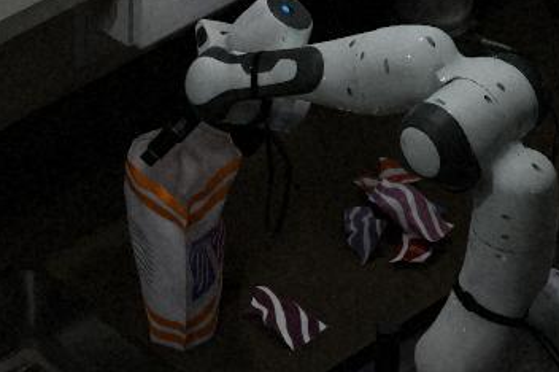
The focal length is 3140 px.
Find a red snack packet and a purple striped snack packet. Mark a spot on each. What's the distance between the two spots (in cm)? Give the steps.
Red snack packet: pixel (416, 248), depth ≈ 465.8 cm
Purple striped snack packet: pixel (361, 240), depth ≈ 468.1 cm
Difference in the image plane ≈ 8.2 cm
Depth difference = 468.1 - 465.8 = 2.3 cm
Distance = √(difference in the image plane² + depth difference²) = √(8.2² + 2.3²) = 8.5 cm
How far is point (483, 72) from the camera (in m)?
3.910
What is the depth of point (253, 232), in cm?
472.4
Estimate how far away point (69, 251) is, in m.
4.680
